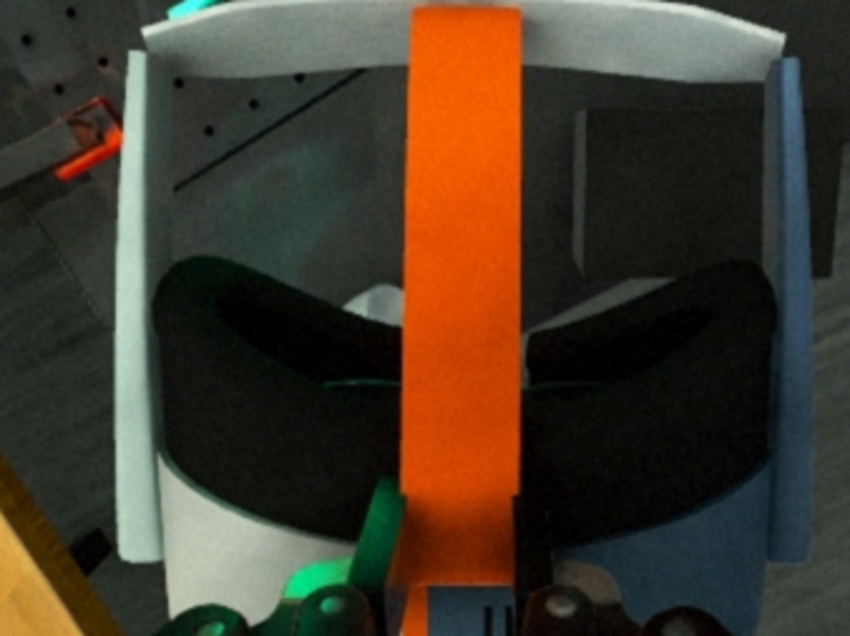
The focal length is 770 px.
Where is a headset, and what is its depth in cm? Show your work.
Position in the image: (705, 463)
Opposite edges: (116, 351), (811, 351)
Apparent size = 811 - 116 = 695 px
Actual size ~ 16.4 cm
Depth = focal length * actual size / apparent size = 770 * 16.4 / 695 = 18.2 cm
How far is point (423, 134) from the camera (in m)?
0.169
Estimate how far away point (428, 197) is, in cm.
16.7
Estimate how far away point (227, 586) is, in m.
0.182
